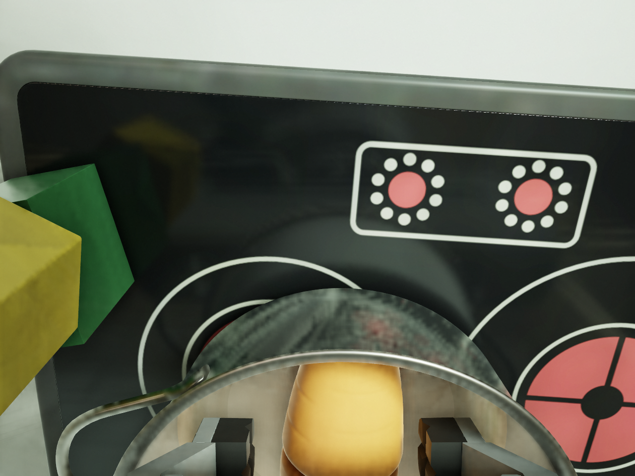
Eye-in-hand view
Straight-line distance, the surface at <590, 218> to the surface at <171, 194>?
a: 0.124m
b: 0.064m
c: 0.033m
a: 0.124m
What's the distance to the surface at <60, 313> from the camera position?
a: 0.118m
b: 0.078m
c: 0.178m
a: 0.118m
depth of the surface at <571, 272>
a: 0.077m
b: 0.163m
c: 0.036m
b: 0.163m
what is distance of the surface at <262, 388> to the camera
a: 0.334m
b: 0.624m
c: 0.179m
c: 0.179m
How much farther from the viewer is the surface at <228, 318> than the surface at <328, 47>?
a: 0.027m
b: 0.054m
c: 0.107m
a: 0.027m
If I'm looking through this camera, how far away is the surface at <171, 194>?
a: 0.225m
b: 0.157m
b: 0.157m
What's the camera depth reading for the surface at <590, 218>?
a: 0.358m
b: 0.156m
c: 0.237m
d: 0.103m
b: 0.156m
